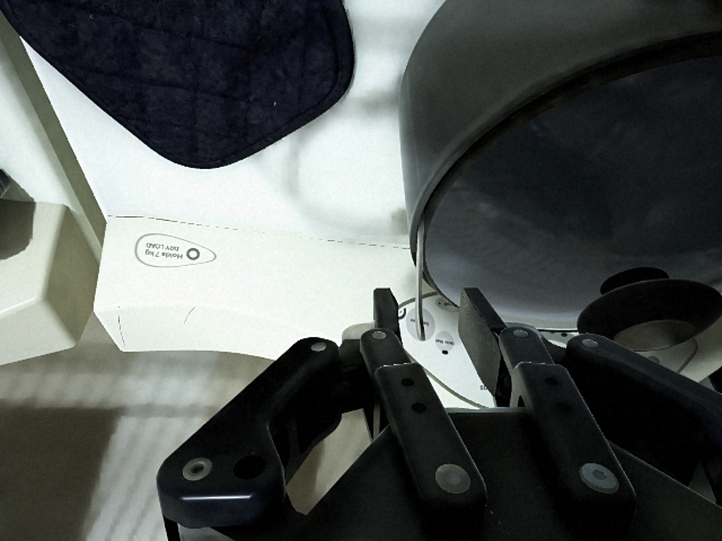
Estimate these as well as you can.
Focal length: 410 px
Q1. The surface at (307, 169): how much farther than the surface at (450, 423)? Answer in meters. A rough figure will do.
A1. about 0.24 m

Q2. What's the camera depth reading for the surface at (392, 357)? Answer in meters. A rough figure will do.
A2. about 0.11 m

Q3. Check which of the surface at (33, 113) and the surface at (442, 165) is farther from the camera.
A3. the surface at (33, 113)

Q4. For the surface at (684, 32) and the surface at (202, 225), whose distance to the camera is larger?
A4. the surface at (202, 225)

